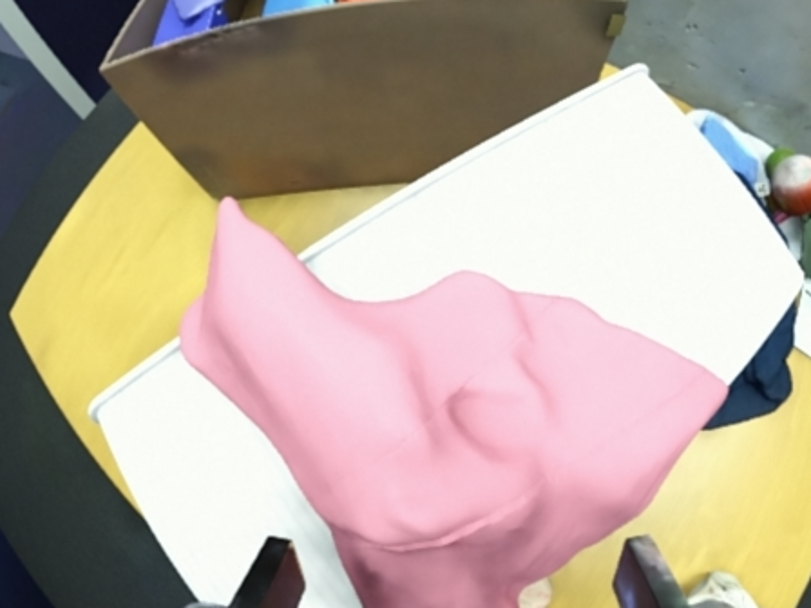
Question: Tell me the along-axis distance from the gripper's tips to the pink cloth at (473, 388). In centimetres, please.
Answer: Roughly 2.8 cm.

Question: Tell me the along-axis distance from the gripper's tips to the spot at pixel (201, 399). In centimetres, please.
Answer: Roughly 5.1 cm.

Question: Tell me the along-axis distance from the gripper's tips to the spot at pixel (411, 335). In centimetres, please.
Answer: Roughly 2.8 cm.

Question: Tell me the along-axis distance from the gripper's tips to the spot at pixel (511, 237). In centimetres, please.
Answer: Roughly 8.8 cm.

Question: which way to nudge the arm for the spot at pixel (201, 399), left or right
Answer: Should be left.

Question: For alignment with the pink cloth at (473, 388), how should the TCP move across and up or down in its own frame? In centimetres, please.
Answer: You'd move 0.4 cm right and 3.9 cm up.

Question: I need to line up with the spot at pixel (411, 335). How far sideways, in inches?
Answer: I'd say 0.5 in left.

